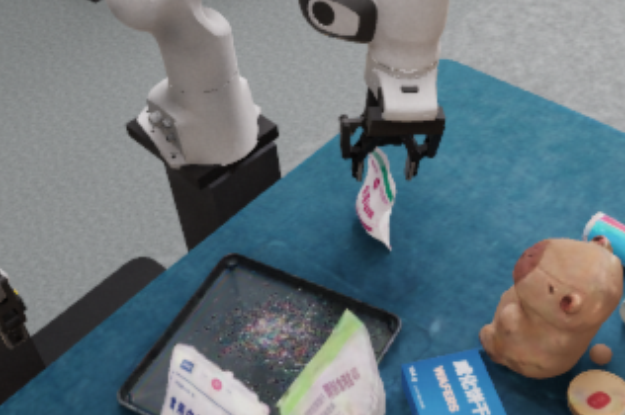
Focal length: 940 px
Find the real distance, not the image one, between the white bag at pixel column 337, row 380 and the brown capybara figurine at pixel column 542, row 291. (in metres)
0.255 m
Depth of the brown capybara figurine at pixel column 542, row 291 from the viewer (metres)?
1.066 m
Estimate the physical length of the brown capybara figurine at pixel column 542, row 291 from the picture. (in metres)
0.182 m
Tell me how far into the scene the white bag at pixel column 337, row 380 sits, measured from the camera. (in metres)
1.079 m
